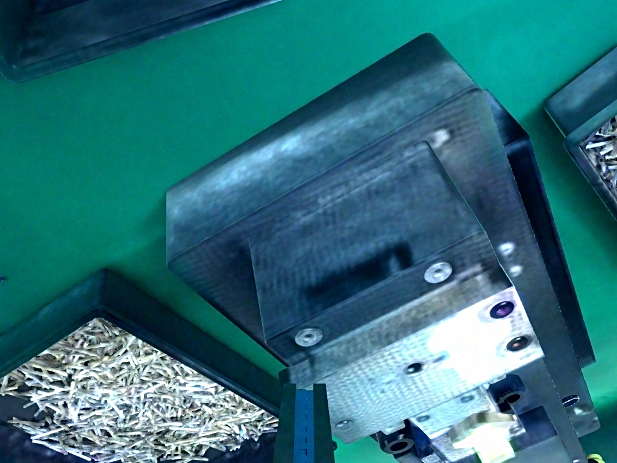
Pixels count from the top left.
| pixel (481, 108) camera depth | 21.5 cm |
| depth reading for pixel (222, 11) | 18.3 cm |
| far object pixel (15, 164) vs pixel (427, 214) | pixel (15, 164) |
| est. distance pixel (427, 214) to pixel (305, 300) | 5.4 cm |
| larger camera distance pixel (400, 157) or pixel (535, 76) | pixel (535, 76) |
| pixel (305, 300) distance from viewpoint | 19.9 cm |
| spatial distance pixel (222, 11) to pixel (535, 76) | 17.2 cm |
